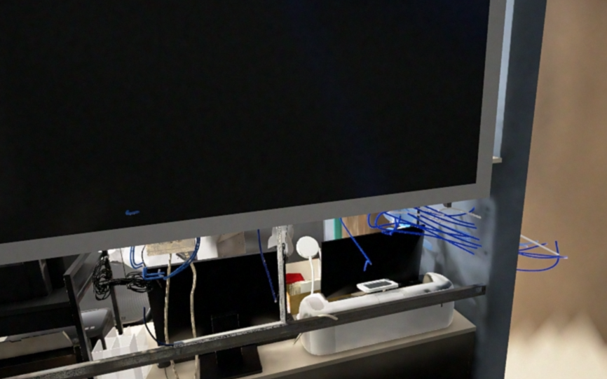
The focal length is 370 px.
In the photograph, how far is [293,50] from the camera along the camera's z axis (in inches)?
33.59

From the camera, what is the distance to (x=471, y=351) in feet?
4.741

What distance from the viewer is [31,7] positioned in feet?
2.297

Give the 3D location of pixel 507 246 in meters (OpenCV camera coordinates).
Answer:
(0.665, 0.189, 1.240)

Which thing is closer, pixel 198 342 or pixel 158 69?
pixel 158 69

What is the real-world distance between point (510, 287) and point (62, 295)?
4.483ft

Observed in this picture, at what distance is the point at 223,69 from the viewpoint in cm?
82.0

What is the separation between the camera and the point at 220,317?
119.2cm

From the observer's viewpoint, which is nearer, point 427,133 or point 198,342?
point 427,133

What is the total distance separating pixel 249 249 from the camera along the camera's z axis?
9.486 ft

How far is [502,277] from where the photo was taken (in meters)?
1.272

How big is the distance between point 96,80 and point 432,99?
2.582 ft

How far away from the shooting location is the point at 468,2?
0.946 meters

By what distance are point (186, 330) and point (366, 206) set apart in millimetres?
726

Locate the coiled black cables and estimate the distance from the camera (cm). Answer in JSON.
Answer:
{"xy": [106, 281], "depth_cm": 98.4}

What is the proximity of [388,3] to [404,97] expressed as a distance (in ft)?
0.722

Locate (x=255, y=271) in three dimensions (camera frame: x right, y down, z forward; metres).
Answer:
(-0.157, 0.267, 1.211)

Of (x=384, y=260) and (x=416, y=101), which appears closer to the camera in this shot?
(x=416, y=101)
